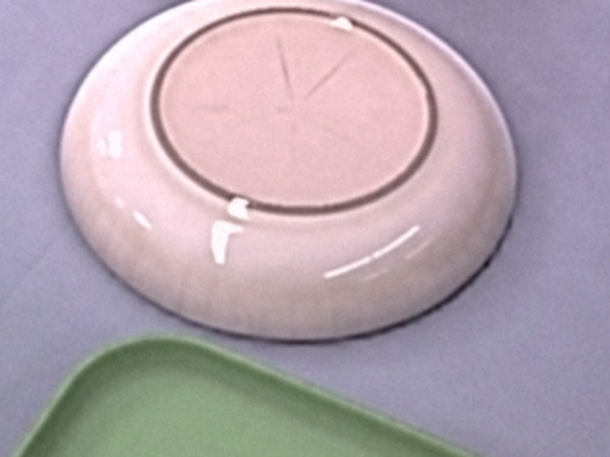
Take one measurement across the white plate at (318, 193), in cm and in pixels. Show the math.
Actual span ≈ 17.4 cm
Edges: (61, 163), (515, 163)
Apparent span = 515 - 61 = 454 px
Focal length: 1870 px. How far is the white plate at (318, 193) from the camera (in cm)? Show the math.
Distance from the camera = focal length * actual span / apparent span = 1870 * 17.4 / 454 = 71.7 cm
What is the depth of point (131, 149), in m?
0.701
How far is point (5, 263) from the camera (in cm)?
69.4
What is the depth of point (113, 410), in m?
0.588
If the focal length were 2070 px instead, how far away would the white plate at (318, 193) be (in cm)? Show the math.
Distance from the camera = focal length * actual span / apparent span = 2070 * 17.4 / 454 = 79.3 cm
